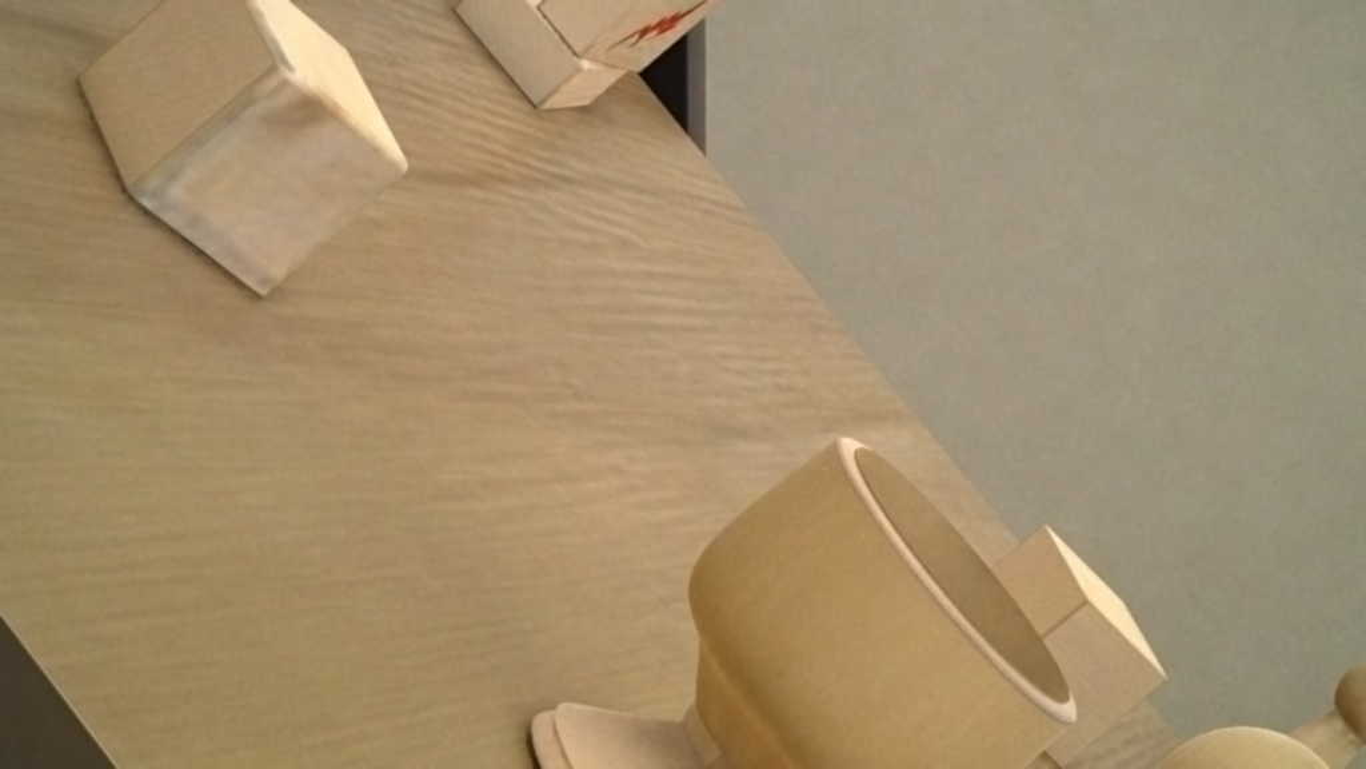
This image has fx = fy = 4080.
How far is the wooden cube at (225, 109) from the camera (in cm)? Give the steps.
Real size ≈ 4.1 cm
Opposite edges: (144, 16), (334, 234)
Apparent size = sqrt((334 - 144)^2 + (234 - 16)^2) = 289 px
Distance from the camera = focal length * real size / apparent size = 4080 * 4.1 / 289 = 57.9 cm
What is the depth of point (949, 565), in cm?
54.8
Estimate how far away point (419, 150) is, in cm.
74.3
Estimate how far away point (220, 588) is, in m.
0.47
